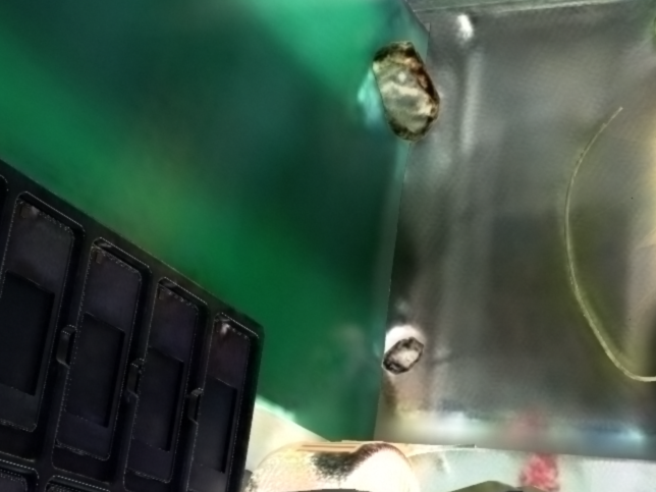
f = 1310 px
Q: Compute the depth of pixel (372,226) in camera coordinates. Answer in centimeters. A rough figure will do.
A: 113 centimeters
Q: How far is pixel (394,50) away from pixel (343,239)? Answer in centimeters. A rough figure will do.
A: 18 centimeters
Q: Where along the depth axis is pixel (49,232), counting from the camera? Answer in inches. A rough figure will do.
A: 26 inches
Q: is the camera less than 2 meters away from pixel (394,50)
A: yes
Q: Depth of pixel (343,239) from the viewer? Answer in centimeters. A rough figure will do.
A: 107 centimeters
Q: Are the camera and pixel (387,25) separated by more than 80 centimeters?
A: yes
